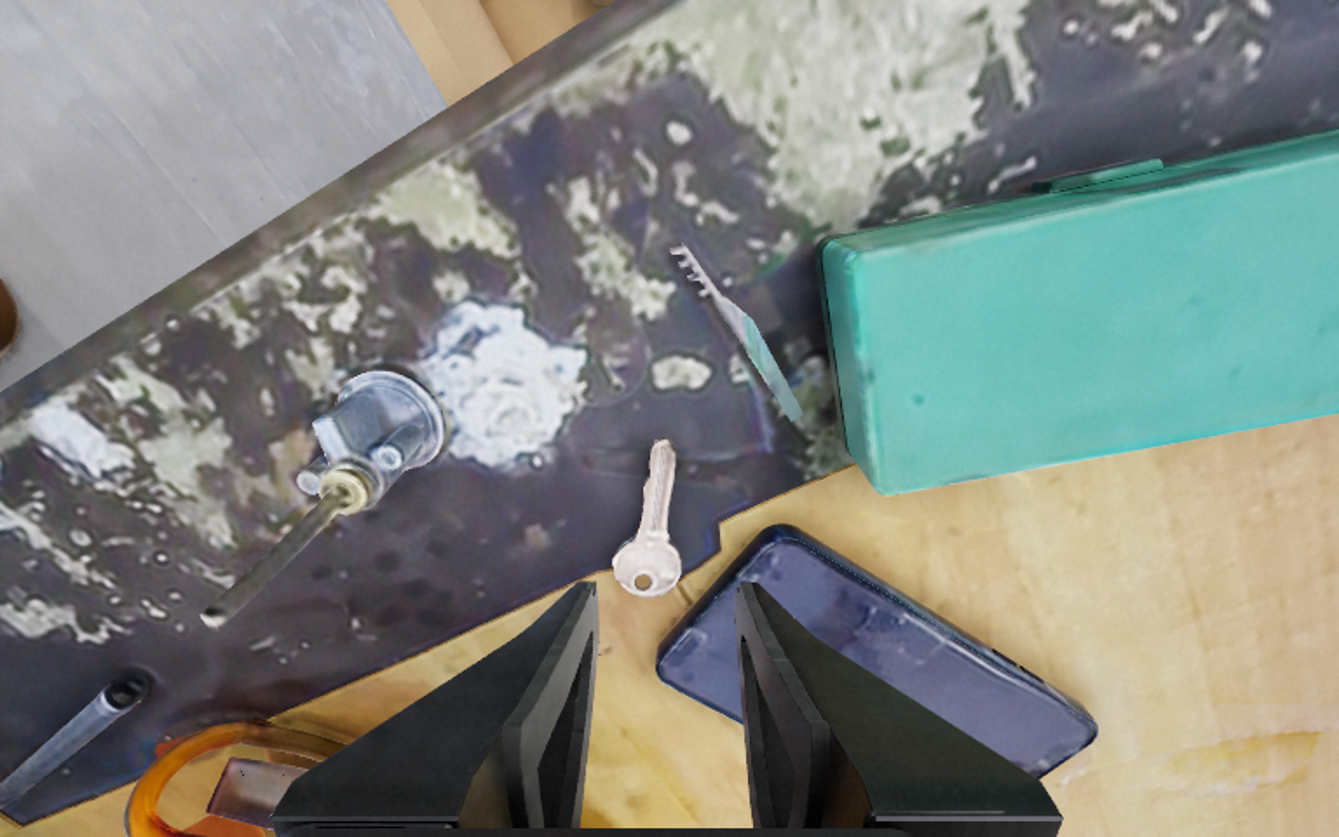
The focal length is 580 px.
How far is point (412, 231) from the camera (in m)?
0.161
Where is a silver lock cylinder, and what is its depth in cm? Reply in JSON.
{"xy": [360, 461], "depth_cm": 16.2}
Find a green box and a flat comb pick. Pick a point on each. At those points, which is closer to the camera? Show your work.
Green box: pixel (1207, 337), depth ≈ 13.8 cm
Flat comb pick: pixel (778, 382), depth ≈ 17.6 cm
Comparison: 13.8 < 17.6
Answer: green box
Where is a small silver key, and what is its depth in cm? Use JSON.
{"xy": [665, 571], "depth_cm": 20.2}
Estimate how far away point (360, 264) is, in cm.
16.4
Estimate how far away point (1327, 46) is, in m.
0.145
